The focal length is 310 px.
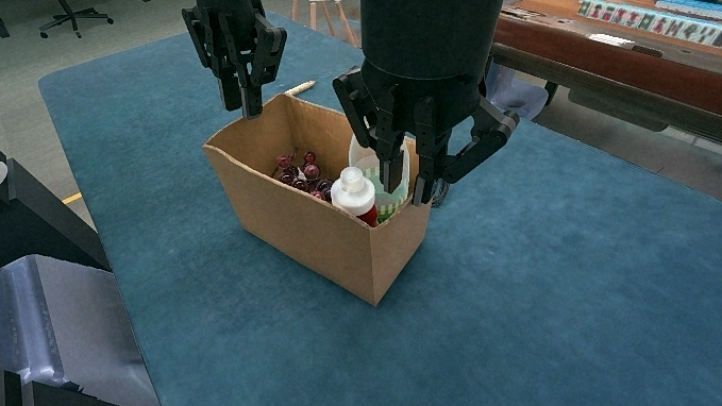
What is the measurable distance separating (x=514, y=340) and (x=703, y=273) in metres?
0.268

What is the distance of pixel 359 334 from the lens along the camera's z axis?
1.182 feet

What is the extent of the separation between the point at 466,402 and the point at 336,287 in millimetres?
185

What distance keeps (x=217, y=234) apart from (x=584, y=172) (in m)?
0.589

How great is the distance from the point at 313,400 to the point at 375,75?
311mm

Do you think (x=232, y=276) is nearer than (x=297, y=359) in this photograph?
No

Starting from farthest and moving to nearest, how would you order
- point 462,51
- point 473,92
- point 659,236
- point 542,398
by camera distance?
point 659,236 → point 542,398 → point 473,92 → point 462,51

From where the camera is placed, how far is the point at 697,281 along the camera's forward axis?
0.391 metres

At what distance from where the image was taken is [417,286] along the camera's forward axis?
397 mm

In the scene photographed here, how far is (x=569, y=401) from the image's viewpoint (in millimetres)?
312

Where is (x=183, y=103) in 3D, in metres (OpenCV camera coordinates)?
(-0.404, -0.225, 0.710)

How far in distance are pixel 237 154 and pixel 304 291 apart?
7.62 inches

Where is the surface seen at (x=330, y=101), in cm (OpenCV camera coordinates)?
(-6.9, -22.4, 69.4)

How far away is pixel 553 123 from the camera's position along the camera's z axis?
6.097 feet

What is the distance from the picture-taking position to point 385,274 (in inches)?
13.99

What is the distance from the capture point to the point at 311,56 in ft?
2.791

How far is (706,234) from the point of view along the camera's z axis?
43.5 cm

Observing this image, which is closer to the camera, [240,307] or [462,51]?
[462,51]

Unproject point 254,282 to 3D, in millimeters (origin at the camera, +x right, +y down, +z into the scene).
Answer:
(-139, 104, 408)

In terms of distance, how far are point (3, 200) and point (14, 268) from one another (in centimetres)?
11.9

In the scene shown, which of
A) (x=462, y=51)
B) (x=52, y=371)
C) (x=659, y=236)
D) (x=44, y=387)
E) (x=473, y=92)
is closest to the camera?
(x=462, y=51)

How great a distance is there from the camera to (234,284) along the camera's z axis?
16.02 inches
